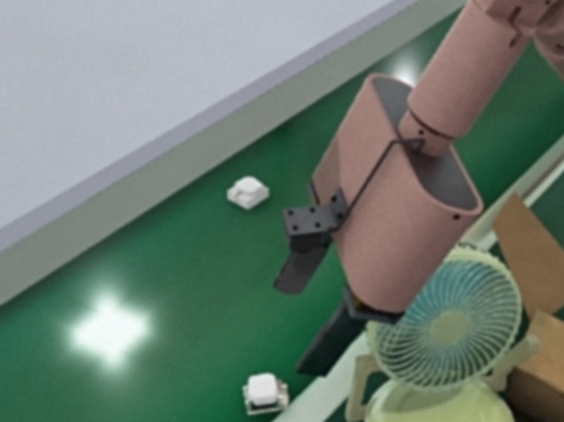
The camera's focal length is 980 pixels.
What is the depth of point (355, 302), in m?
0.663
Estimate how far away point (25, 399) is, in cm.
101.9
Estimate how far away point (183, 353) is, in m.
1.082
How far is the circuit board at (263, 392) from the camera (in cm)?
105.2
